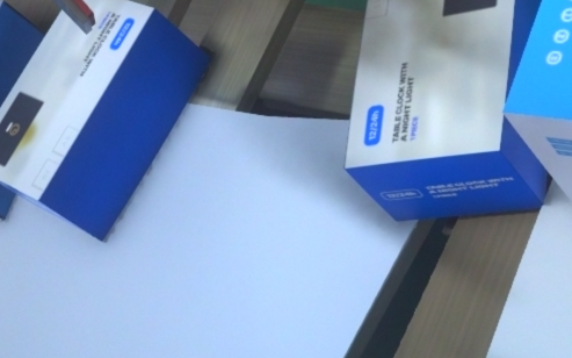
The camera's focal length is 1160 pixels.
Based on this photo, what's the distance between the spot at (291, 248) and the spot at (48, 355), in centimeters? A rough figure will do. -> Best guess: 21 centimetres.
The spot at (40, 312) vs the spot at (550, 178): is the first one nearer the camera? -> No
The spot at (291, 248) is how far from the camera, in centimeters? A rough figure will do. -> The spot at (291, 248) sits about 77 centimetres away.
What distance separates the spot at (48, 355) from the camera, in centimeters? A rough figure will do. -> It's roughly 84 centimetres from the lens.
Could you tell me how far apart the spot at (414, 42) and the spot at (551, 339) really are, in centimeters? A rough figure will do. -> Around 19 centimetres, point to point.
